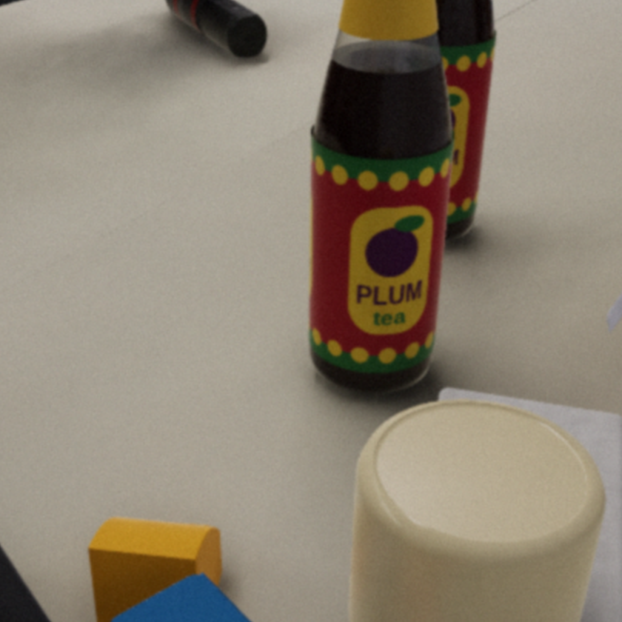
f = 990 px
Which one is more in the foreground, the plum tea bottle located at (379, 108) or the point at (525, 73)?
The plum tea bottle located at (379, 108).
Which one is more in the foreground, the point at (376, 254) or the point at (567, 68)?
The point at (376, 254).
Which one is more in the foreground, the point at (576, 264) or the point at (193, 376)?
The point at (193, 376).
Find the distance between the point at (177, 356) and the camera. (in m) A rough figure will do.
Approx. 0.42 m.
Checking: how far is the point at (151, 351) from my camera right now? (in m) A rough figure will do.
Approx. 0.42 m.
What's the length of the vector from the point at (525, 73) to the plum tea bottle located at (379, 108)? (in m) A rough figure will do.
Approx. 0.45 m.
